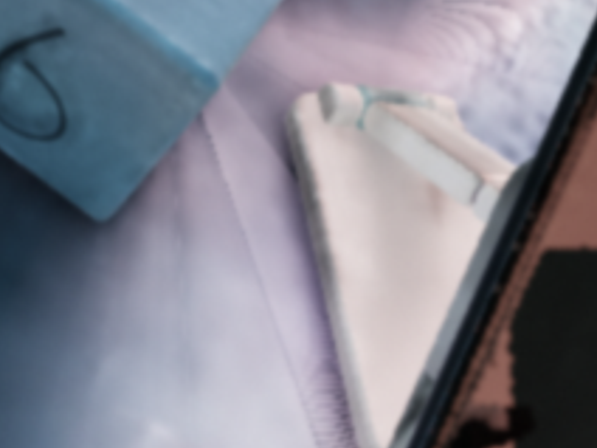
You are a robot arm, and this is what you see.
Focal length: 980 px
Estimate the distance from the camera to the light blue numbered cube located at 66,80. Roughly 0.220 metres.
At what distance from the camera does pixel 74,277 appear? Roughly 0.244 metres.
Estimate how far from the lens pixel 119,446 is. Roughly 0.230 metres.
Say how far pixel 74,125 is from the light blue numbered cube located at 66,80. Roughly 0.013 metres.
